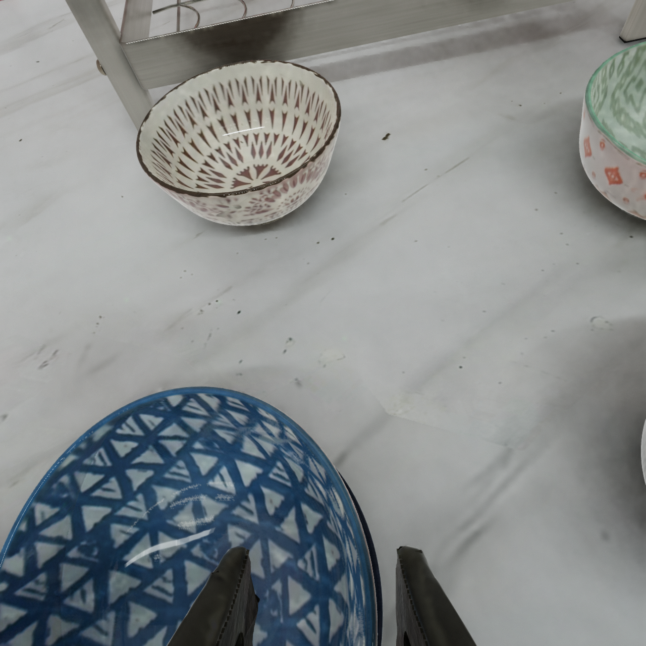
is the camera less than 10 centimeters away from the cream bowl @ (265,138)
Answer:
no
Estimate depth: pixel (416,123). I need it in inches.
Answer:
11.9 inches
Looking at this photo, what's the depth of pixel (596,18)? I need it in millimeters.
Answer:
339 millimeters
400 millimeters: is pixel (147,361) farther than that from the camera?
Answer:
no
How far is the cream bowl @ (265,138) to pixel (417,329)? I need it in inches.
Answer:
6.5 inches
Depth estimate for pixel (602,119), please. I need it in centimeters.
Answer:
24.0 centimeters
